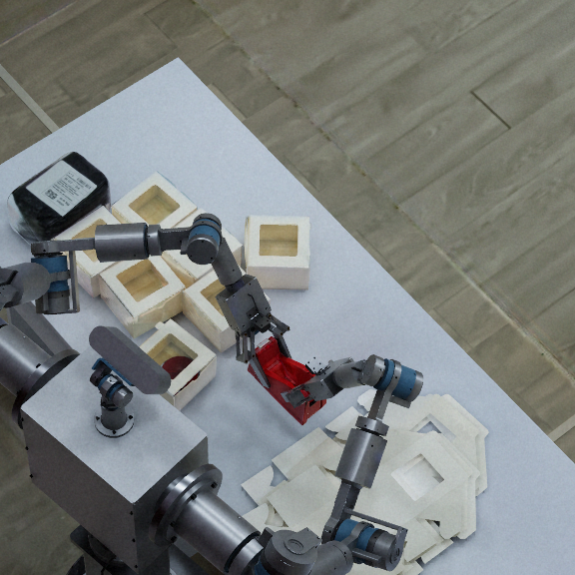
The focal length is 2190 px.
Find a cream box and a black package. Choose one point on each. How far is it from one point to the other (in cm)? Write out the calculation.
Cream box: at (286, 264), depth ≈ 460.3 cm
Black package: at (30, 215), depth ≈ 460.2 cm
Gap in the image plane ≈ 54.6 cm
Depth gap = 460.3 − 460.2 = 0.1 cm
Distance = √(gap in the image plane² + depth gap²) = √(54.6² + 0.1²) = 54.6 cm
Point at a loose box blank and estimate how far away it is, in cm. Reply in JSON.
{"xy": [449, 425], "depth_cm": 450.6}
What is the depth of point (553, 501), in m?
4.440
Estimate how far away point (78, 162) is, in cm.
467.4
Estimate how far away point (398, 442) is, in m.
4.462
